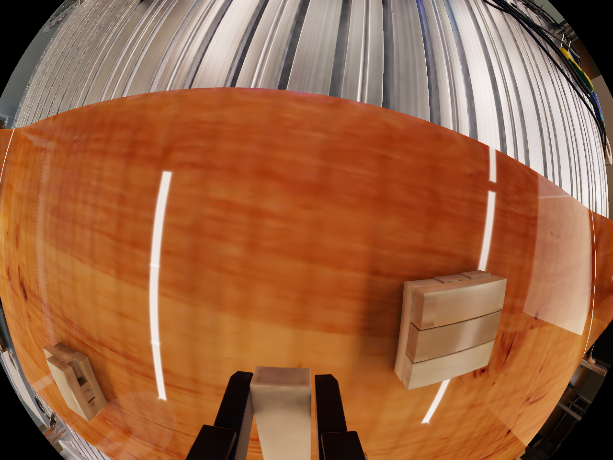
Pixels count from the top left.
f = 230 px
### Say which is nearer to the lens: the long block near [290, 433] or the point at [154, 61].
The long block near [290, 433].

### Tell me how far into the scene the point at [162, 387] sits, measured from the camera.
15 centimeters.

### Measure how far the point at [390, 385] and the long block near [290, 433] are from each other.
11 centimeters.

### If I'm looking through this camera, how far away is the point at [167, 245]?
15 centimeters.

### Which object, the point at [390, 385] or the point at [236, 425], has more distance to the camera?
The point at [390, 385].

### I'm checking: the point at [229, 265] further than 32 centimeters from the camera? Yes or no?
No.

